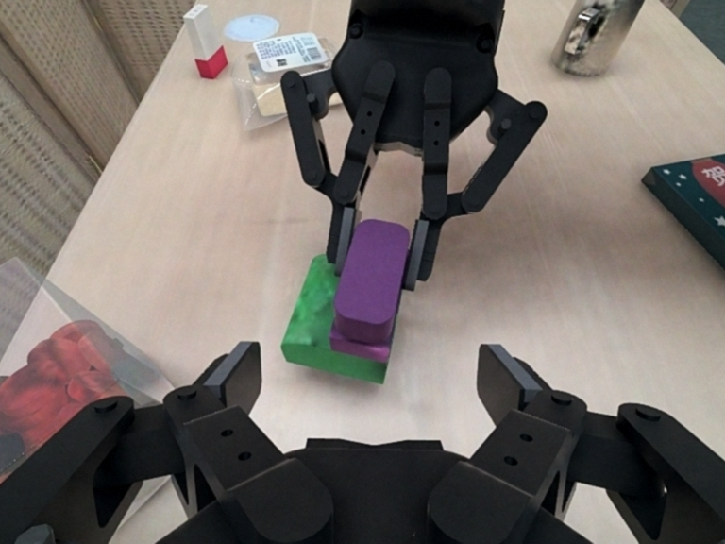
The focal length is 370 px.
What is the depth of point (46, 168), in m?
0.70
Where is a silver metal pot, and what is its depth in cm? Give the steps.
Pixel: (597, 26)
Endpoints: (567, 18), (621, 45)
Apparent size = sqrt((621 - 567)^2 + (45 - 18)^2) = 60 px
Actual size ≈ 6.8 cm
Distance from the camera = focal length * actual size / apparent size = 370 * 6.8 / 60 = 41.9 cm
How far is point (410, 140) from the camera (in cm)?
18.5
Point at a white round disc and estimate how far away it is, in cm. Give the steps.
Pixel: (241, 32)
Endpoints: (223, 28), (279, 28)
Apparent size = 279 - 223 = 56 px
Actual size ≈ 7.7 cm
Distance from the camera = focal length * actual size / apparent size = 370 * 7.7 / 56 = 50.9 cm
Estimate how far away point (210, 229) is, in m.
0.32
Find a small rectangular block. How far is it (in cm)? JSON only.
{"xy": [211, 66], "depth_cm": 43.7}
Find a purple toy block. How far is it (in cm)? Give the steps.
Pixel: (374, 255)
Endpoints: (355, 355), (382, 220)
Apparent size = sqrt((382 - 355)^2 + (355 - 220)^2) = 138 px
Actual size ≈ 7.1 cm
Distance from the camera = focal length * actual size / apparent size = 370 * 7.1 / 138 = 19.0 cm
